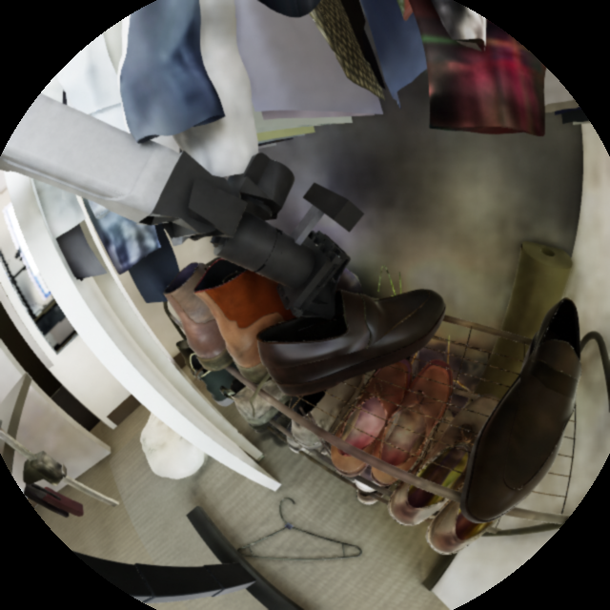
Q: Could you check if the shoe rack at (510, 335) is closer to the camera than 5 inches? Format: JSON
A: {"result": false}
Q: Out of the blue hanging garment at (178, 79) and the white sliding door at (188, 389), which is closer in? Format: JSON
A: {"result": "blue hanging garment"}
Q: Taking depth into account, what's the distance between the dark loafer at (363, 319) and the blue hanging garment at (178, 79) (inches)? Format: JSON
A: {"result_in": 13.2}
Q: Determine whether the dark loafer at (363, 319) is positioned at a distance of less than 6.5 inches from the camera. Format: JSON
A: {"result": false}
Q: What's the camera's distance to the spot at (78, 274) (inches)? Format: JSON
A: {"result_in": 8.0}
